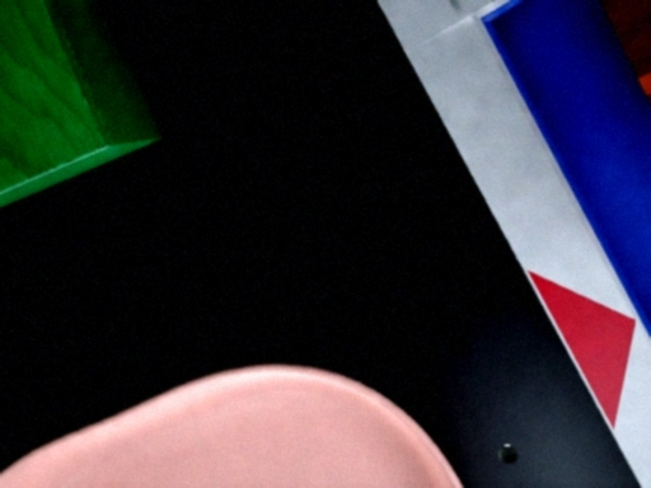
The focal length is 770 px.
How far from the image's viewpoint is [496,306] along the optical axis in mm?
185

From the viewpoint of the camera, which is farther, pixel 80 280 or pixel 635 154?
pixel 80 280

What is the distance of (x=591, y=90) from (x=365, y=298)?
7.5 cm

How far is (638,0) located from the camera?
122 millimetres

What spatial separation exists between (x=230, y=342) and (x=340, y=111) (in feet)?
0.214

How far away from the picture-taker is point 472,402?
191mm

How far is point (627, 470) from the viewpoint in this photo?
0.188 m

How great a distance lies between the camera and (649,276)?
150mm

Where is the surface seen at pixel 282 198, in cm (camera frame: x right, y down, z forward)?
(-1.0, -1.1, 18.8)

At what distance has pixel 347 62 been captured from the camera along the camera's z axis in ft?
0.590

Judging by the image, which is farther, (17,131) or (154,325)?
(154,325)

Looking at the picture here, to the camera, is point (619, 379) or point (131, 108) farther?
point (131, 108)

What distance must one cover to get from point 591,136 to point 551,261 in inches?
1.09

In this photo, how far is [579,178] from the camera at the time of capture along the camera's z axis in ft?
0.493

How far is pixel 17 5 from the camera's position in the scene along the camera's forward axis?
0.154 metres

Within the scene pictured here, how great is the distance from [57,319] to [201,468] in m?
0.055

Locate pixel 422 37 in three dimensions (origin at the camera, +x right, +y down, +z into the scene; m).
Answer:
(0.017, -0.035, 0.132)

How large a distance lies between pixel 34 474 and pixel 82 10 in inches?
4.54

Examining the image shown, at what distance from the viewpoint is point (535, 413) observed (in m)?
0.189

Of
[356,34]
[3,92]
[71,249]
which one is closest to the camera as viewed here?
[3,92]

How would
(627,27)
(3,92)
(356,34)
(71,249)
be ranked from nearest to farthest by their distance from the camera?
(627,27), (3,92), (356,34), (71,249)

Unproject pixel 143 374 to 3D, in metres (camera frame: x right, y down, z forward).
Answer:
(-0.048, 0.034, 0.203)
